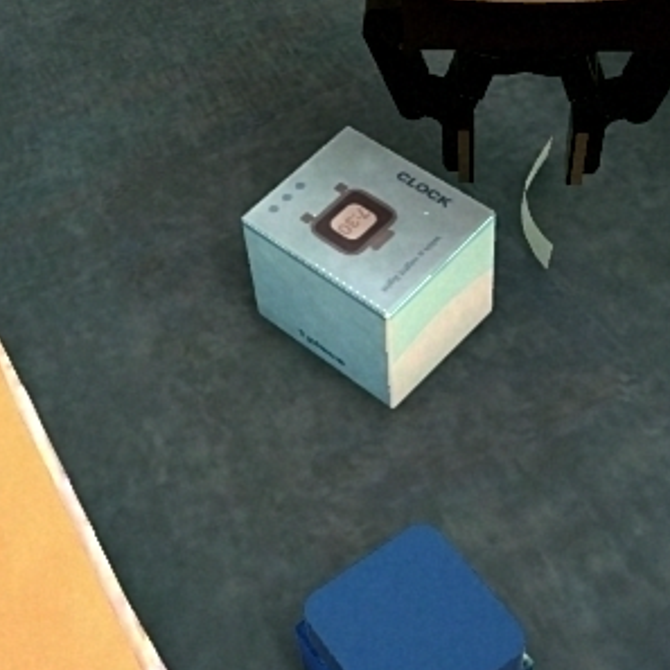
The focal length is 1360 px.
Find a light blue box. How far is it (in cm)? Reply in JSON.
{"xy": [382, 314], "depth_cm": 54.0}
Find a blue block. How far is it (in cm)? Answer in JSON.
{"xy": [404, 598], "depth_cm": 47.6}
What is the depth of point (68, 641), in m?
0.54
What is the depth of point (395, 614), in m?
0.47
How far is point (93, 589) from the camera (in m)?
0.55
